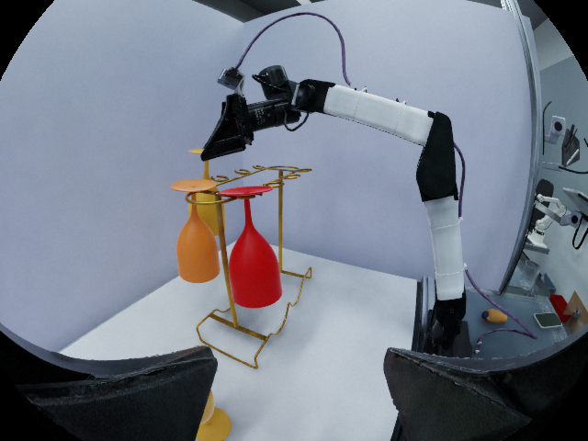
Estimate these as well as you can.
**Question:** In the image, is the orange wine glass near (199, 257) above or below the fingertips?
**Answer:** Above.

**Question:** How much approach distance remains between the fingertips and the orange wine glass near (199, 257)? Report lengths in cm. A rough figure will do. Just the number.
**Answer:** 23

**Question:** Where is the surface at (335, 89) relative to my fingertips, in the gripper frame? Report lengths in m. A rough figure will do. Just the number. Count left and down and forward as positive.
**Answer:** [-0.07, -0.18, 0.31]

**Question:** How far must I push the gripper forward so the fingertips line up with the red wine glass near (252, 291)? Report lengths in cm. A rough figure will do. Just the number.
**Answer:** 18

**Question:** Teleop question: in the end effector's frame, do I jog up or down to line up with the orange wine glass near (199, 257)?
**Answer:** down

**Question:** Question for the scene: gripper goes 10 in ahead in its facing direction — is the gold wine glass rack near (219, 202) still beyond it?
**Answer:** No.

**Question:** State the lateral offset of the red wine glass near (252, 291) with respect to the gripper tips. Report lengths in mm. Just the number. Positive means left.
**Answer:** 60

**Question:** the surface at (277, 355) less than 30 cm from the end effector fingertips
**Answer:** No.

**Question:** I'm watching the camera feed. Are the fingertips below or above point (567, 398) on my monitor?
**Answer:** Above.

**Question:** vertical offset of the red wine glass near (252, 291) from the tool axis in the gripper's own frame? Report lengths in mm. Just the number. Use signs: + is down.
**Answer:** 108

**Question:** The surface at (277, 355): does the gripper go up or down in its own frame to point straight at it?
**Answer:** down

